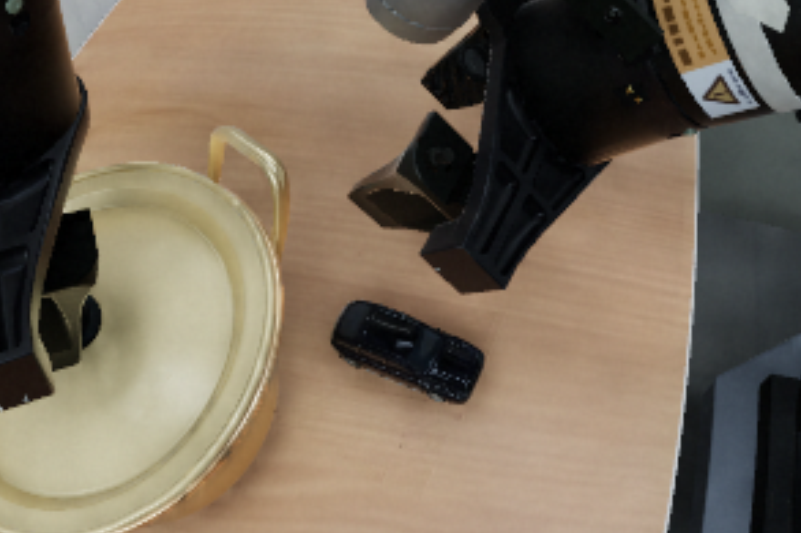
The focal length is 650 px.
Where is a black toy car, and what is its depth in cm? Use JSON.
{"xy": [441, 356], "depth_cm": 27.8}
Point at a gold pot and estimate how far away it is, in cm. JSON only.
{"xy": [233, 466], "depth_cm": 25.6}
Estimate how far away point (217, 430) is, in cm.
21.1
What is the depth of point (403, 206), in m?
0.245
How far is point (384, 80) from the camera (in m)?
0.381
